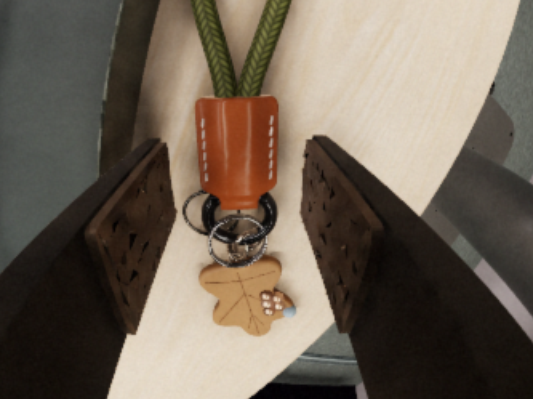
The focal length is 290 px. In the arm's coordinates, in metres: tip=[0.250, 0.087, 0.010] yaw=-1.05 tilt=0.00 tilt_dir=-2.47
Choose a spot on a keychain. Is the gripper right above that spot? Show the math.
Keychain: pixel (232, 178)
Where the gripper would land: (237, 171)
Error right in the picture ≈ -0.001 m
Error up in the picture ≈ -0.003 m
Picture right, in the arm's axes = (cos(yaw), sin(yaw)) = (cos(-1.05), sin(-1.05)) = (0.498, -0.867)
Picture up, in the arm's axes = (-sin(yaw), cos(yaw)) = (0.867, 0.498)
Move = error right * picture right + error up * picture up = -0.001 * (0.498, -0.867) + (-0.003) * (0.867, 0.498) = (-0.003, -0.001) m
Goal = tip + move = (0.250, 0.087) + (-0.003, -0.001) = (0.247, 0.086) m
Distance to move = sqrt((-0.003)^2 + (-0.001)^2) = 0.003 m
Lined up (within 0.02 m)? 0.003 < 0.02, so yes
